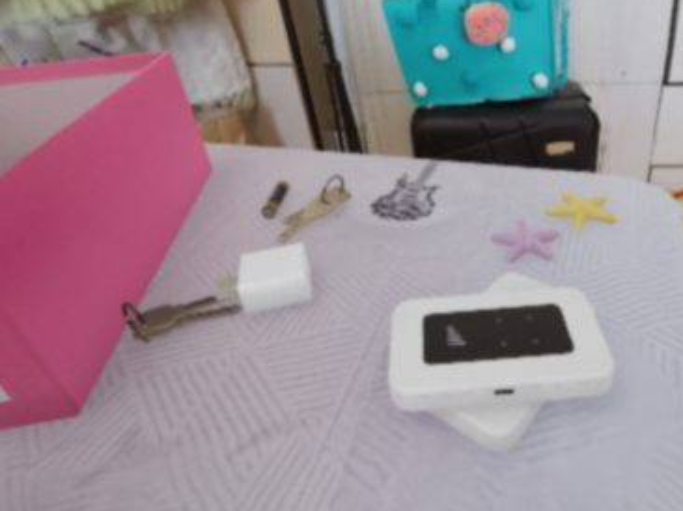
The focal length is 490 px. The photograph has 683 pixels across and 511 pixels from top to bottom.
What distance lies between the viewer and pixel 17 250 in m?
0.25

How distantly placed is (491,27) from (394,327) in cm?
71.5

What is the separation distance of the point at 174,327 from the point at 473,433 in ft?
0.60

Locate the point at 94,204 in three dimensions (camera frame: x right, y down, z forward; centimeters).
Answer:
(-12.6, -3.1, 30.8)

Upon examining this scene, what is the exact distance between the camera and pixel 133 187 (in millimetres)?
351

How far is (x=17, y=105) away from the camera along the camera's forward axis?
0.47m

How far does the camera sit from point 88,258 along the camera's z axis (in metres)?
0.30

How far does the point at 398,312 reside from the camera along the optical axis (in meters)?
0.24

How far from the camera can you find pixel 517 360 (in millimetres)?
199

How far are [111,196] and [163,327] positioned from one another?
0.08 metres

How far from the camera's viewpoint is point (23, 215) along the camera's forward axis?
0.26m

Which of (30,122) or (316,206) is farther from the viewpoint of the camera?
(30,122)

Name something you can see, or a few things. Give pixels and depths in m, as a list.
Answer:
- white charger plug [277,276]: 0.297 m
- teal handbag [476,13]: 0.759 m
- white pocket wifi router [424,368]: 0.208 m

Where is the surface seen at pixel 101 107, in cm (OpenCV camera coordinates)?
(-13.2, -9.1, 32.7)

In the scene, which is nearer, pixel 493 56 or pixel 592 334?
pixel 592 334

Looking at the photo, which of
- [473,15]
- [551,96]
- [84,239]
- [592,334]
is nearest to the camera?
[592,334]

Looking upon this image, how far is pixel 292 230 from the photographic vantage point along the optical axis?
14.63 inches

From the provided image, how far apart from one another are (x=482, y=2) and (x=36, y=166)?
0.70 meters
